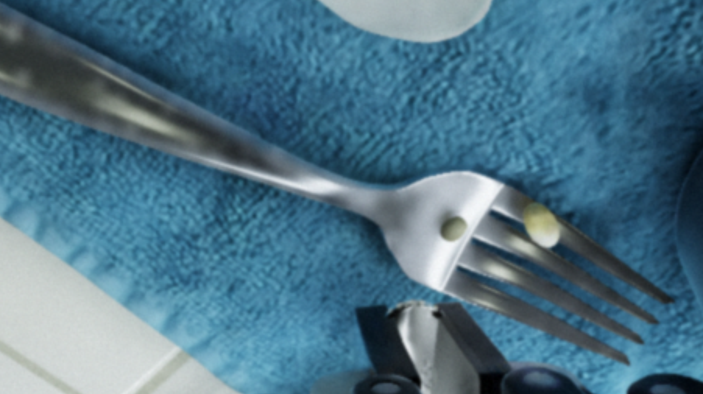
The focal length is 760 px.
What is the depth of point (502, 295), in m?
0.180
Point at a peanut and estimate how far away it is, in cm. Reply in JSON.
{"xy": [547, 228], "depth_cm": 16.8}
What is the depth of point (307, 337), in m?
0.190
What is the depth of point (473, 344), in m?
0.145
